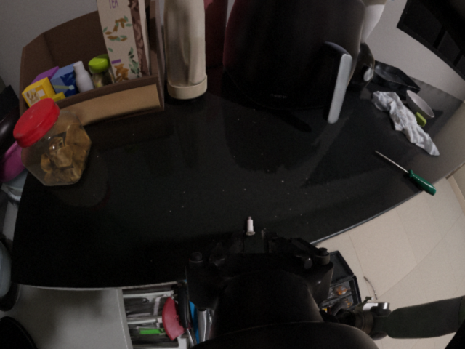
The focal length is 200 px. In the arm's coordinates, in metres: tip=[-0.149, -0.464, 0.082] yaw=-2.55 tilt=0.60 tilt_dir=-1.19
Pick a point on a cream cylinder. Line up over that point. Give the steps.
Cream cylinder: at (189, 34)
Where the gripper would land: (250, 236)
Gap right in the image ≈ -0.101 m
Gap up in the image ≈ 0.241 m
Image right, in the arm's axes = (cos(yaw), sin(yaw)) = (cos(-2.55), sin(-2.55)) = (-0.830, -0.558)
Image up, in the arm's axes = (-sin(yaw), cos(yaw)) = (0.558, -0.830)
Move = gap right · image right + gap up · image up = -0.101 · (-0.830, -0.558) + 0.241 · (0.558, -0.830) = (0.218, -0.144) m
Goal = tip + move = (-0.149, -0.464) + (0.218, -0.144) = (0.069, -0.608) m
Distance to move = √(0.218² + (-0.144)²) = 0.261 m
Lined up before moving (within 0.02 m)? 0.261 ≥ 0.02, so no
